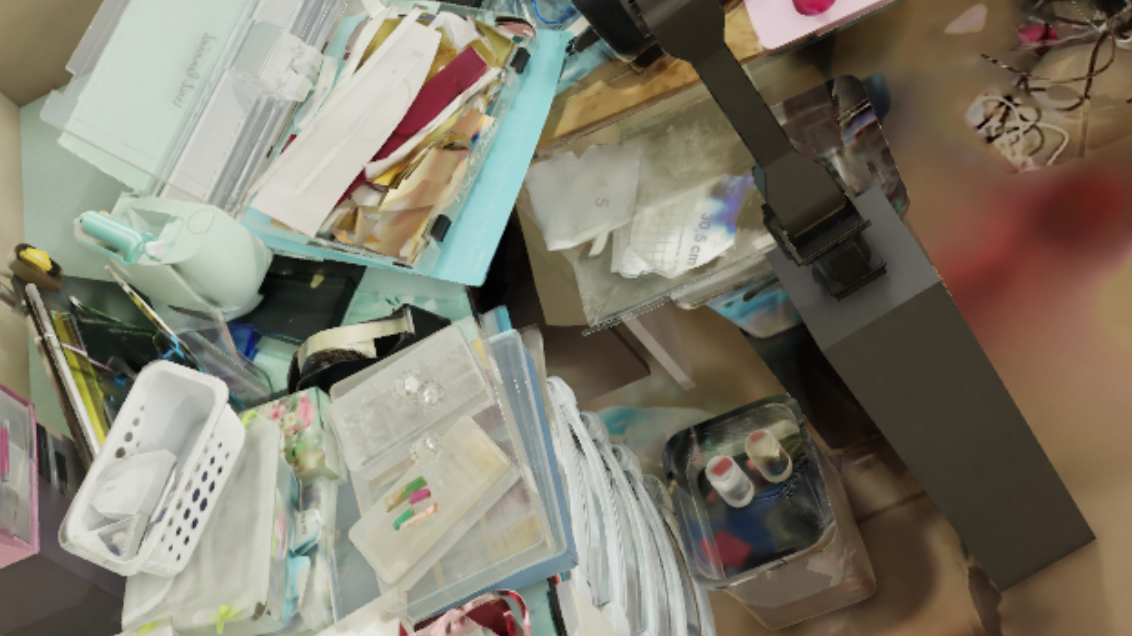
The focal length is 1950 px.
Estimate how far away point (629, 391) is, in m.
2.955
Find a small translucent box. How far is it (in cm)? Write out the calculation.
Pixel: (469, 482)
Endpoints: (370, 565), (496, 439)
Size in the image = sqrt((496 - 370)^2 + (565 - 439)^2) = 178 px
Physical size ≈ 17.8 cm
Depth = focal length * physical size / size in the image = 1950 * 17.8 / 178 = 195.0 cm
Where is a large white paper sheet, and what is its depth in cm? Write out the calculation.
Pixel: (349, 106)
Endpoints: (280, 221), (425, 27)
Size in the image = sqrt((425 - 280)^2 + (221 - 27)^2) = 242 px
Physical size ≈ 29.4 cm
Depth = focal length * physical size / size in the image = 1950 * 29.4 / 242 = 236.9 cm
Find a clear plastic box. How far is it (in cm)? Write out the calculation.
Pixel: (200, 80)
Endpoints: (94, 18), (486, 157)
Size in the image = sqrt((486 - 94)^2 + (157 - 18)^2) = 416 px
Physical size ≈ 51.2 cm
Depth = focal length * physical size / size in the image = 1950 * 51.2 / 416 = 240.0 cm
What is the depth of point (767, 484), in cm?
257.8
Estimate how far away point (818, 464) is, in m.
2.480
